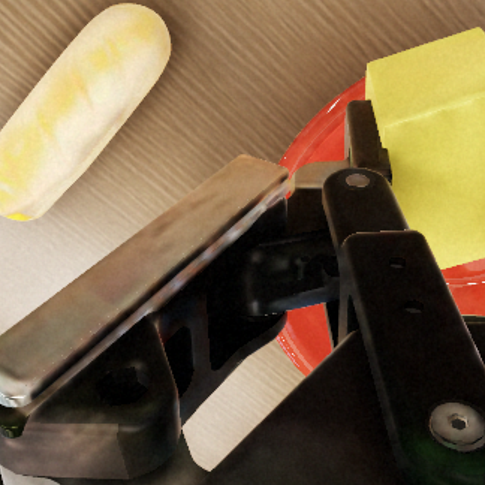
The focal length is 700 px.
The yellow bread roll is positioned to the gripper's left.
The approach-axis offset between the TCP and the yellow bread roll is 6.7 centimeters.
